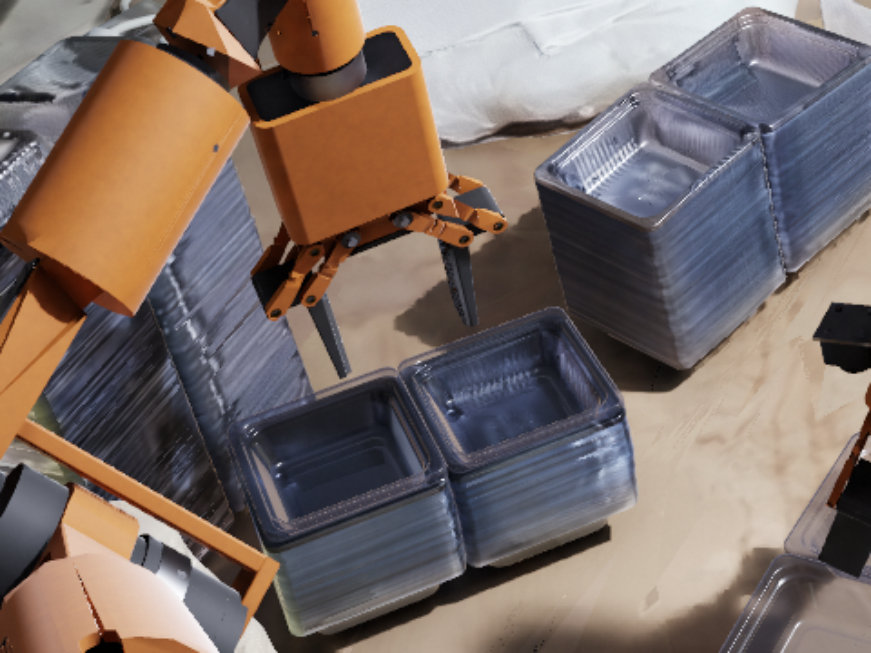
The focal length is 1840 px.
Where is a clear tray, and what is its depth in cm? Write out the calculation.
Pixel: (294, 450)
Edges: (245, 483), (593, 353)
Apparent span = sqrt((593 - 245)^2 + (483 - 353)^2) = 371 px
True span ≈ 20.8 cm
Depth = focal length * true span / apparent span = 1840 * 20.8 / 371 = 103.2 cm
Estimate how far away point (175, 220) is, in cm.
70.3
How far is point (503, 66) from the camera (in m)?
1.38
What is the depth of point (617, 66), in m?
1.35
